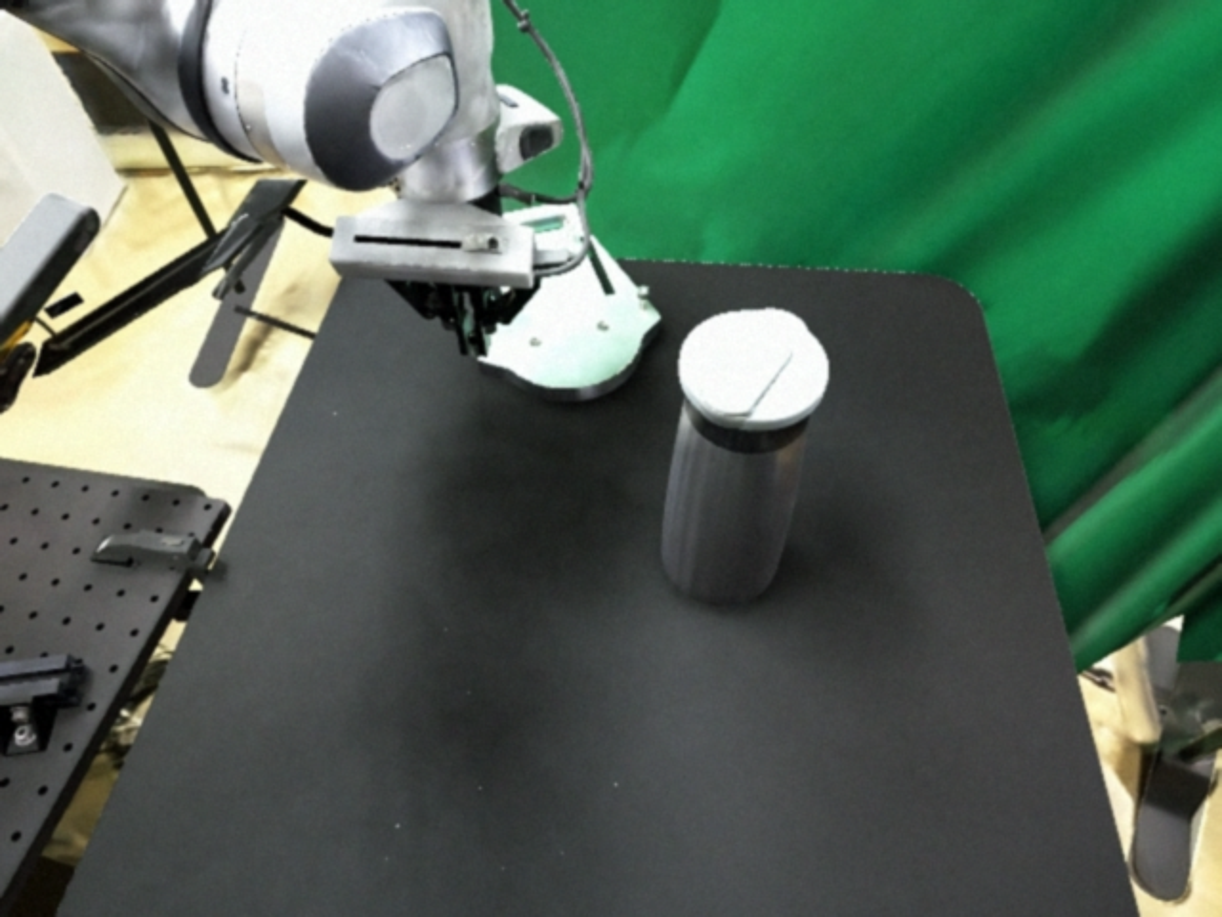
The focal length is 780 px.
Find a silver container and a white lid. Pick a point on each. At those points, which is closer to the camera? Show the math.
Silver container: pixel (707, 490), depth ≈ 50.5 cm
White lid: pixel (743, 358), depth ≈ 45.5 cm
Comparison: 45.5 < 50.5
Closer: white lid
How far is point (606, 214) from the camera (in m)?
1.074
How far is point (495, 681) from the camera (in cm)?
58.9
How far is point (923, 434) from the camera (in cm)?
71.9
